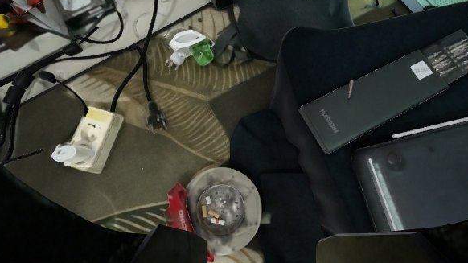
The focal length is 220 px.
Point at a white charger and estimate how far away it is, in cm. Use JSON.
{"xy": [76, 155], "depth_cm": 36.4}
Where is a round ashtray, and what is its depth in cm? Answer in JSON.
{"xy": [219, 239], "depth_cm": 36.0}
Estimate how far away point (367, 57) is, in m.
0.266
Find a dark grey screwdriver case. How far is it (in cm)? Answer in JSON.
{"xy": [416, 70], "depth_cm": 24.7}
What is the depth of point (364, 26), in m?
0.277
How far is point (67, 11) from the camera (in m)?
0.462
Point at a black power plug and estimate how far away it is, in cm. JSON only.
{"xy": [157, 118], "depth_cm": 41.6}
